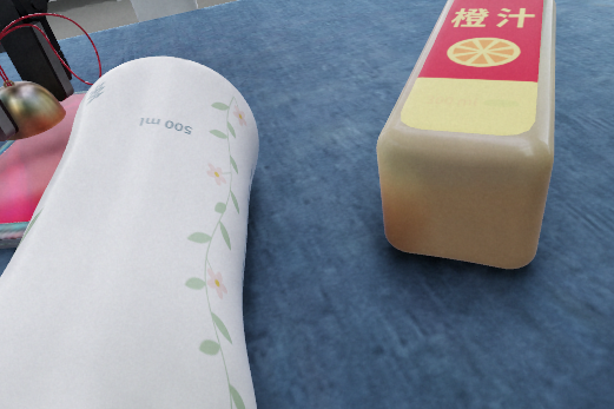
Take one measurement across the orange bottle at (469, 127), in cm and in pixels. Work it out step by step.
Physical size ~ 4.5 cm
Edge pixels: (384, 125), (553, 130)
Apparent size = sqrt((553 - 384)**2 + (130 - 125)**2) = 169 px
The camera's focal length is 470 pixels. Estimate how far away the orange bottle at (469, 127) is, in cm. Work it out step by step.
Distance from the camera = focal length * physical size / apparent size = 470 * 4.5 / 169 = 12.5 cm
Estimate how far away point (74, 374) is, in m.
0.067
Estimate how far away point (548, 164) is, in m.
0.118
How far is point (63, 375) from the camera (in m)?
0.066
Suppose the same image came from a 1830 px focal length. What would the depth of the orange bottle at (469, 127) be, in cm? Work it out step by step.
Distance from the camera = focal length * physical size / apparent size = 1830 * 4.5 / 169 = 48.7 cm
